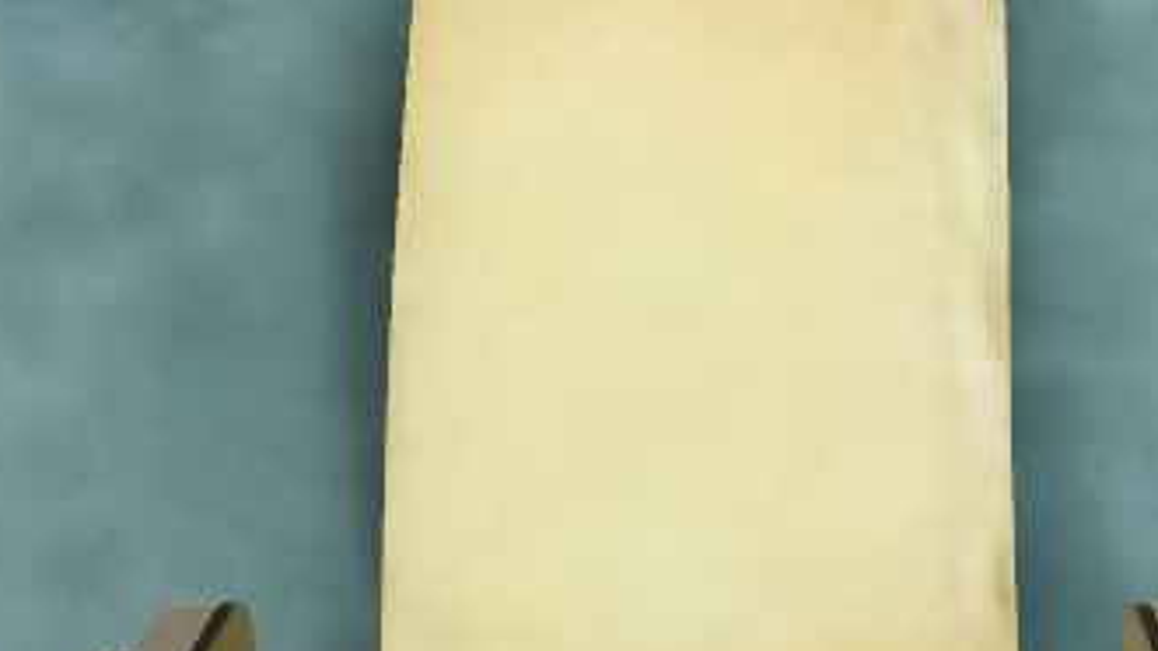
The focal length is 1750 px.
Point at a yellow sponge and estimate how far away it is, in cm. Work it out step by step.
Position in the image: (729, 208)
Opposite edges: (388, 353), (1010, 353)
Size in pixels = 1010 − 388 = 622 px
True size ≈ 6.9 cm
Depth = focal length × true size / size in pixels = 1750 × 6.9 / 622 = 19.4 cm
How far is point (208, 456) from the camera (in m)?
0.225
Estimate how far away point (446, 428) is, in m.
0.193
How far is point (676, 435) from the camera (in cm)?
19.3
